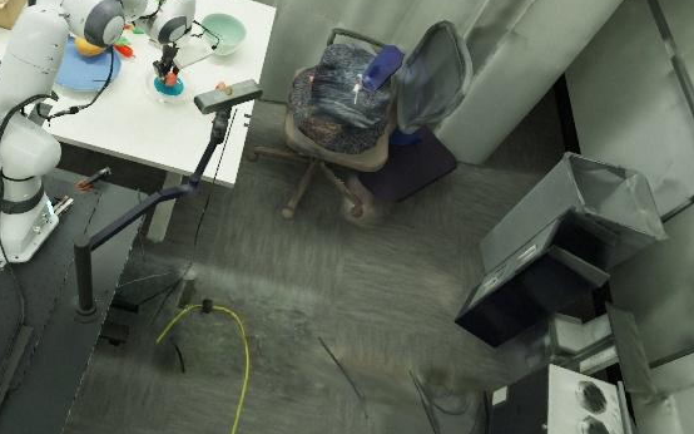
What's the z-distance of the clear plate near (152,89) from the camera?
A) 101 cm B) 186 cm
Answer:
B
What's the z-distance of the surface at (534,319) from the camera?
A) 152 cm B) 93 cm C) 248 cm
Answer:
C
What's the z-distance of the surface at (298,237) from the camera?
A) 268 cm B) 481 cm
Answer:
A
